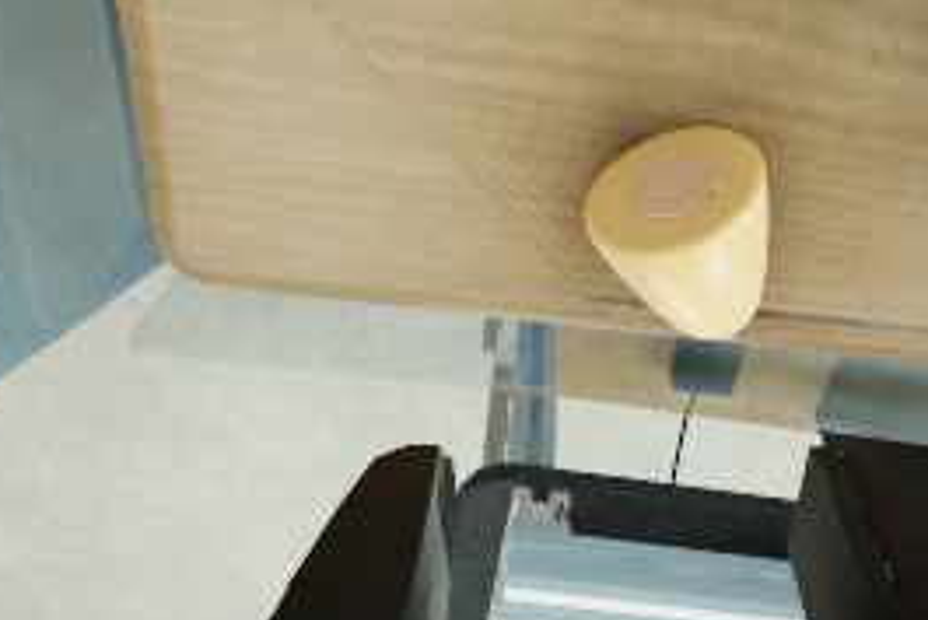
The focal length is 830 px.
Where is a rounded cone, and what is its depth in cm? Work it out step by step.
Position in the image: (691, 204)
Endpoints: (675, 130), (675, 328)
Span in the image = 328 - 130 = 198 px
True span ≈ 4.1 cm
Distance from the camera = focal length · true span / span in the image = 830 · 4.1 / 198 = 17.2 cm
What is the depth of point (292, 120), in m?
0.18
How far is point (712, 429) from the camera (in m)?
1.09
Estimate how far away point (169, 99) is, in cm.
17.5
